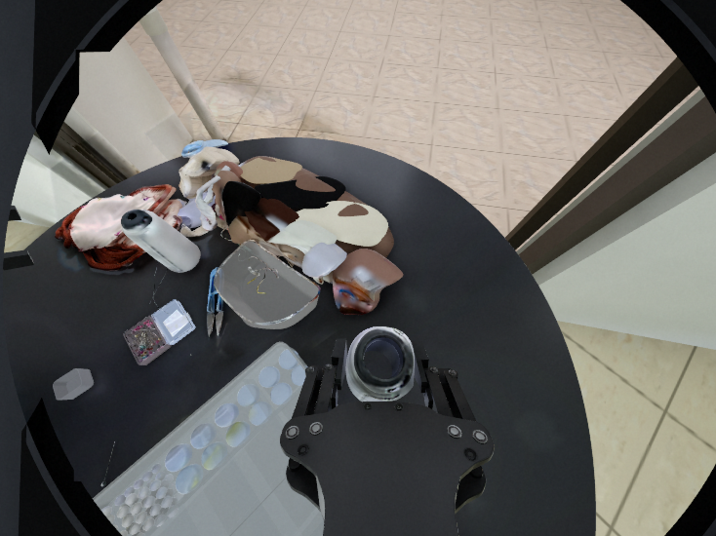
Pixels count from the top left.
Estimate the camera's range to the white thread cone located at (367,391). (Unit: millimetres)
148 mm

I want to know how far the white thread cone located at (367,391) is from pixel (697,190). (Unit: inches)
28.7 in

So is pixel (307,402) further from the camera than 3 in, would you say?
yes

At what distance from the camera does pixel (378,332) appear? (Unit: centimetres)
15.0 cm

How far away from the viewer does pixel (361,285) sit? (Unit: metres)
0.346 m

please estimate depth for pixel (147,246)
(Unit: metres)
0.327 m

